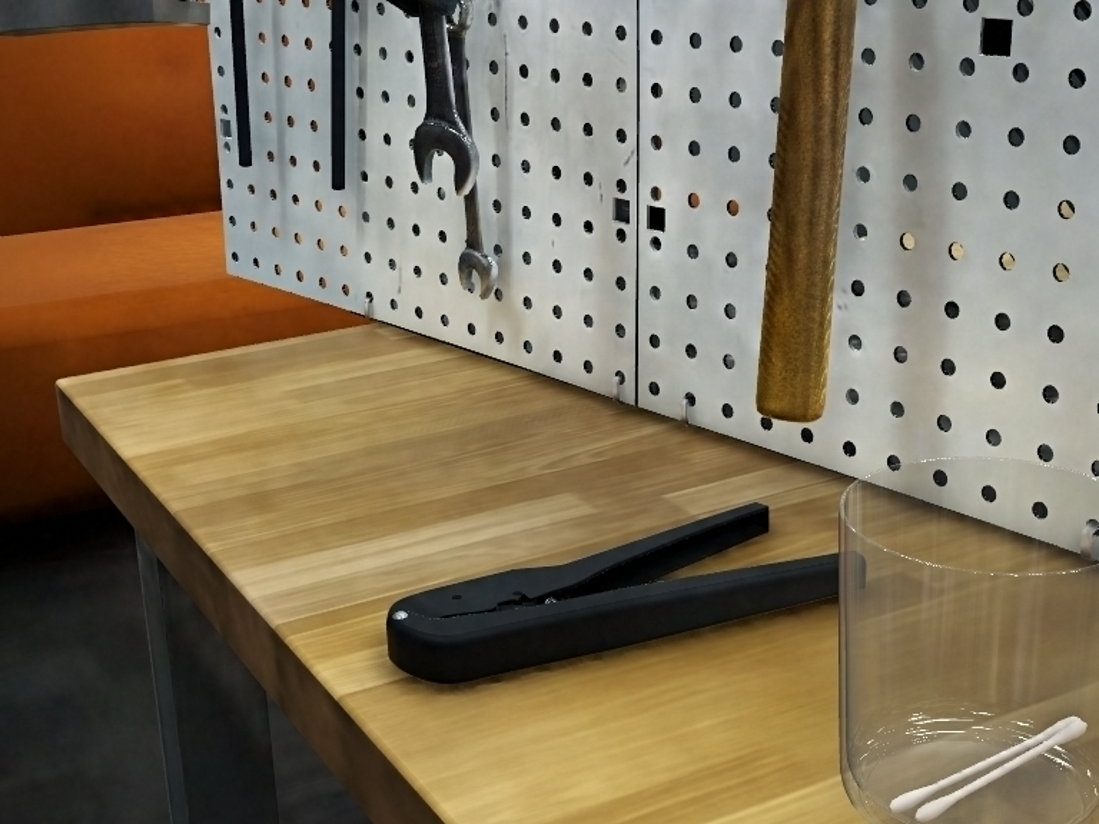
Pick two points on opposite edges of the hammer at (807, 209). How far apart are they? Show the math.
Real span ≈ 2.7 cm
Edges: (771, 207), (839, 212)
Span in pixels = sqrt((839 - 771)^2 + (212 - 207)^2) = 68 px
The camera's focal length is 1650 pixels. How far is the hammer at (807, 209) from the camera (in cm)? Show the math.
Distance = focal length * real span / span in pixels = 1650 * 2.7 / 68 = 65.5 cm
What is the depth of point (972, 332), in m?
0.695
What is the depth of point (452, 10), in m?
0.754
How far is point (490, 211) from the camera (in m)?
0.925
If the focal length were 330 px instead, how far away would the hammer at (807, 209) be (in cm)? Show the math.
Distance = focal length * real span / span in pixels = 330 * 2.7 / 68 = 13.1 cm
